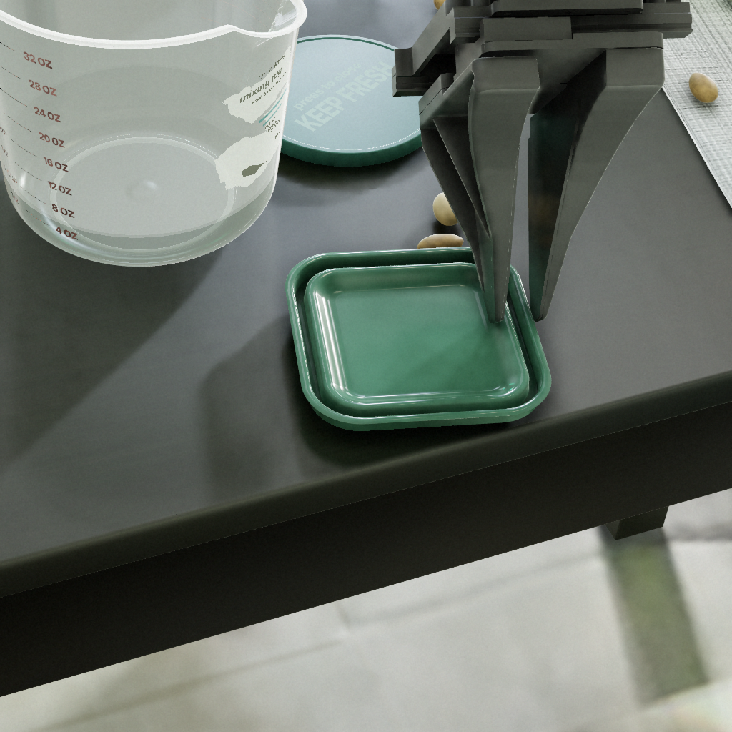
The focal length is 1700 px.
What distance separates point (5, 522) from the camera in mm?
567

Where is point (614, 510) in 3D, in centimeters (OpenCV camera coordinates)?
(10.3, 6.0, 70.3)

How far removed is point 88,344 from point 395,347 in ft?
0.372

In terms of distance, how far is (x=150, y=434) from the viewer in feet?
1.966

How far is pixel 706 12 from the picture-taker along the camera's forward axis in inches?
32.17

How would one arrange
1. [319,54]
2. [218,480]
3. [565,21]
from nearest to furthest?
[565,21], [218,480], [319,54]

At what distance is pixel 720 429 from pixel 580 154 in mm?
160

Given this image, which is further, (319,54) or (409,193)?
(319,54)

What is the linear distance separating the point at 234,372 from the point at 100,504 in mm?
78

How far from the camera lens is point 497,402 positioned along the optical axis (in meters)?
0.607

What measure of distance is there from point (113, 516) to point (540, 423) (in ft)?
0.517

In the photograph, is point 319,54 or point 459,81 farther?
point 319,54

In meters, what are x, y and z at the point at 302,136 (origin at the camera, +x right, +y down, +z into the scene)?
(-0.027, -0.096, 0.715)

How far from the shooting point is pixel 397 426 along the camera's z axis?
0.600m

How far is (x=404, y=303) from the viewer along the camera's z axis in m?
0.645

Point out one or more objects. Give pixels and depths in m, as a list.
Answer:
- almond (708, 94): 0.755 m
- green square lid (385, 343): 0.629 m

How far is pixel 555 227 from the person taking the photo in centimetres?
60.8

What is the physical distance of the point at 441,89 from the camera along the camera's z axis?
598 mm
